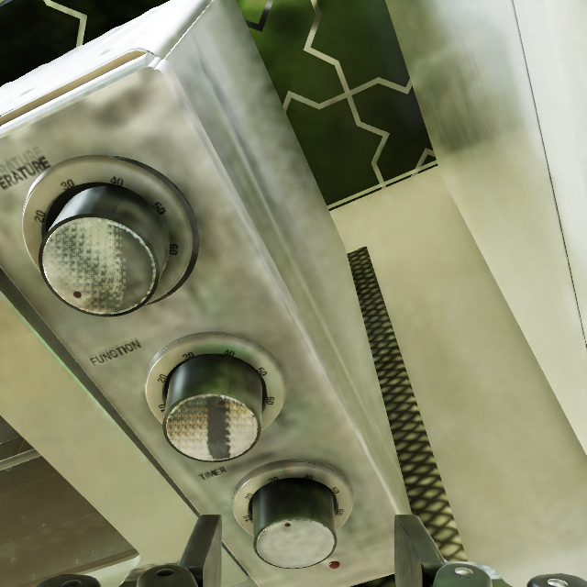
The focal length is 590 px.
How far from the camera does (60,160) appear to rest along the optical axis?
150mm

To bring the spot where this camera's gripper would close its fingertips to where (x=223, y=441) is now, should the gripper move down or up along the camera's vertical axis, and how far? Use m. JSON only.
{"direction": "up", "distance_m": 0.031}

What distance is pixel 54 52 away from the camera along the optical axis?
21.70 inches

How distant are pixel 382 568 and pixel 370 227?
37.9cm

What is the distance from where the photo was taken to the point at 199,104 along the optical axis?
17.5cm

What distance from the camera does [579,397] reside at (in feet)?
0.753

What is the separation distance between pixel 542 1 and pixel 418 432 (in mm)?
271

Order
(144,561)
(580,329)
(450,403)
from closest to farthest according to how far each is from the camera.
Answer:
(580,329), (144,561), (450,403)

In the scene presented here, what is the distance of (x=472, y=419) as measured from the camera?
13.35 inches

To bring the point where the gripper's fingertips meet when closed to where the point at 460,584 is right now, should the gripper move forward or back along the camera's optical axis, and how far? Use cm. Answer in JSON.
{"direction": "back", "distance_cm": 5.4}

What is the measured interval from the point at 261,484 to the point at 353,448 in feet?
0.115

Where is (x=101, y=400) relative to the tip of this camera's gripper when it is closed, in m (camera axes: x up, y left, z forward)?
(0.041, 0.066, 0.012)

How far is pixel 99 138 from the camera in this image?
0.148m

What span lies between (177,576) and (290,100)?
1.698 ft

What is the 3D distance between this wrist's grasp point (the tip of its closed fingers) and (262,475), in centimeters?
3.5

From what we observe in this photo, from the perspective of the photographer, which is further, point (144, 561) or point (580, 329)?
point (144, 561)

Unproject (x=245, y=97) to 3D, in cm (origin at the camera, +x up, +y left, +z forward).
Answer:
(9.0, 2.2, 27.2)

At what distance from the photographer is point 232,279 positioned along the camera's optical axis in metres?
0.170

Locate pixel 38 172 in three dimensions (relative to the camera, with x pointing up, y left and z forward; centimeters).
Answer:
(3.1, 6.5, 15.2)

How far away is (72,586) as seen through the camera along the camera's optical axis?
0.124 meters

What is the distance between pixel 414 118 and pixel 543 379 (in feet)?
1.117

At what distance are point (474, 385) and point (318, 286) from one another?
0.481ft

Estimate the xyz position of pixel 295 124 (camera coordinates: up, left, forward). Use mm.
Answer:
(170, -2, 594)

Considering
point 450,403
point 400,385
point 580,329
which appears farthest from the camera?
point 400,385

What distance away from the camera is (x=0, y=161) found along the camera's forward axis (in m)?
0.150

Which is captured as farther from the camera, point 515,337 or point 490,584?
point 515,337

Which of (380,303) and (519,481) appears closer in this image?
(519,481)
